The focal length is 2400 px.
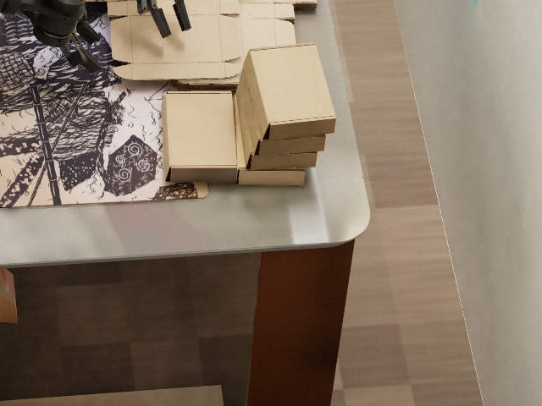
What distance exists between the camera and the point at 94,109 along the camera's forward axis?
4475 mm

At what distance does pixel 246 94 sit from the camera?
438.4 centimetres

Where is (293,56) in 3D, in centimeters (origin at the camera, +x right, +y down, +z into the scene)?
(4.1, -26.8, 437.0)

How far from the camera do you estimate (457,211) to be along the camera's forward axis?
512.7 cm

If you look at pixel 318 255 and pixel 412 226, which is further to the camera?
pixel 412 226

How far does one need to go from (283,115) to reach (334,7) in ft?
4.726

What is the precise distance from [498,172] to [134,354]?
876 millimetres

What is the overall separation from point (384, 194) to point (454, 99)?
342 mm

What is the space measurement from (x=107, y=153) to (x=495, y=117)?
2.648 ft

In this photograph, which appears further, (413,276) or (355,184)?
(413,276)

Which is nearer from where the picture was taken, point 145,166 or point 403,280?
point 145,166

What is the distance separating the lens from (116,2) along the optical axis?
461.4 cm

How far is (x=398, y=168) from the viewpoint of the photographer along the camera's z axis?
5.380 meters

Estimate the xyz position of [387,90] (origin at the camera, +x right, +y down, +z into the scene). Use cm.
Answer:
(26.8, -25.9, 552.4)

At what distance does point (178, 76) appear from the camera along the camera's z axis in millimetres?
4504

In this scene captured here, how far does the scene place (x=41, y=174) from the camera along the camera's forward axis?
14.334 feet

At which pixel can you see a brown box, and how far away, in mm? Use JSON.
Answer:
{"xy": [298, 74], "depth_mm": 4344}

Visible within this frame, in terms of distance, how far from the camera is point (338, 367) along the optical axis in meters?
5.028
